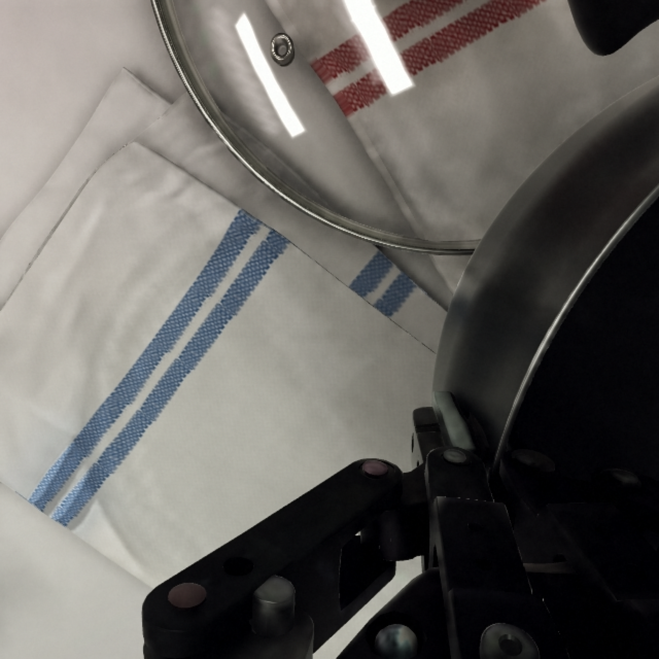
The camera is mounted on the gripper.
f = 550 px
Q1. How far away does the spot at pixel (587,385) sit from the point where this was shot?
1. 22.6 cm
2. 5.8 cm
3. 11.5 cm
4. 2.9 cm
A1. 1.

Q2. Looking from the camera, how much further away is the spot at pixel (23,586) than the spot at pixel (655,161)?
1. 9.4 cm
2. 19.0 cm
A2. 2.

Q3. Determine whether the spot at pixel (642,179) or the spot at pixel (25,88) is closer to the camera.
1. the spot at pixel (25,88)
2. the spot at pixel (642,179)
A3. 2.

